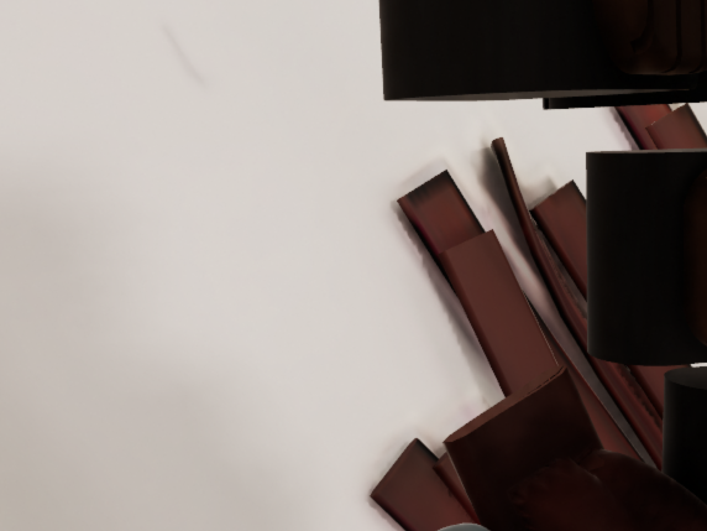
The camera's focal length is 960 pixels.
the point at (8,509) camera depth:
18.7 centimetres
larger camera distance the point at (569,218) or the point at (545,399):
the point at (569,218)
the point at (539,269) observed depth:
23.3 centimetres
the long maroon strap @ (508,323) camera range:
22.6 centimetres
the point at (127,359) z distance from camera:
20.0 centimetres
